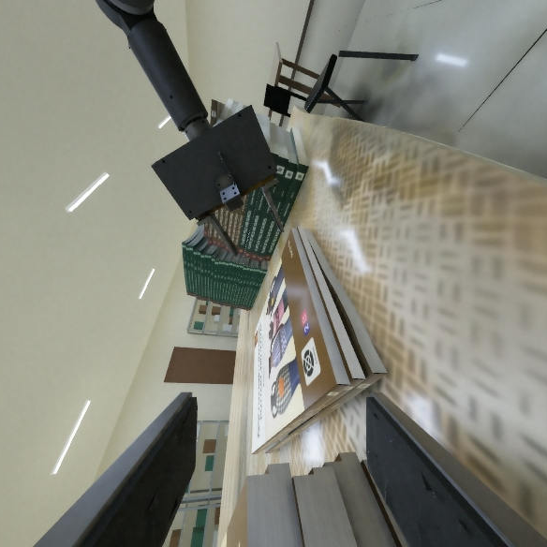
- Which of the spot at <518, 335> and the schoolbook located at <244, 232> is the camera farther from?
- The schoolbook located at <244, 232>
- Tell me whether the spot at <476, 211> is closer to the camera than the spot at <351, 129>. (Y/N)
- Y
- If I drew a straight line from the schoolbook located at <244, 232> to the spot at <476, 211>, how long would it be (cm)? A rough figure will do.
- 42 centimetres
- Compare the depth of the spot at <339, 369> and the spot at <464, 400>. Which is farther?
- The spot at <339, 369>
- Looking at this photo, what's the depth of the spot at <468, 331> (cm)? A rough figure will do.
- 8 centimetres
